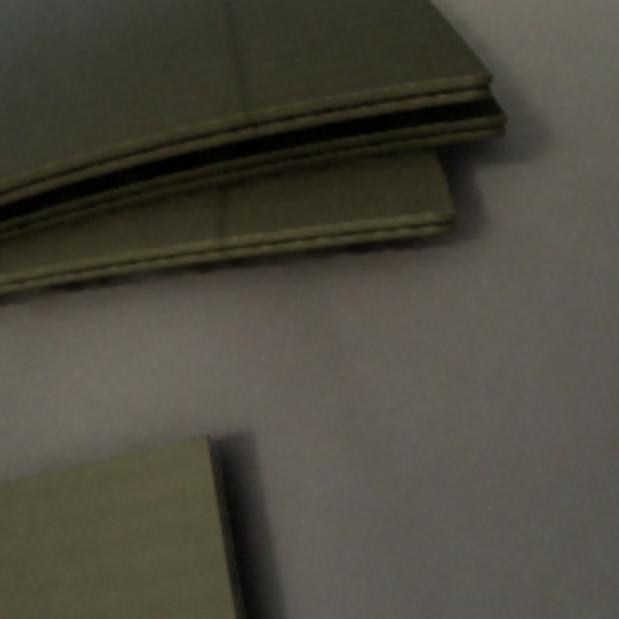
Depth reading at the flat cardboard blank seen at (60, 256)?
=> 12.1 cm
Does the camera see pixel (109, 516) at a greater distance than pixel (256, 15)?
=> no
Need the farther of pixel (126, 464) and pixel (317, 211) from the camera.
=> pixel (317, 211)
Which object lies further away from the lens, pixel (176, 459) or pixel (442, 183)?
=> pixel (442, 183)
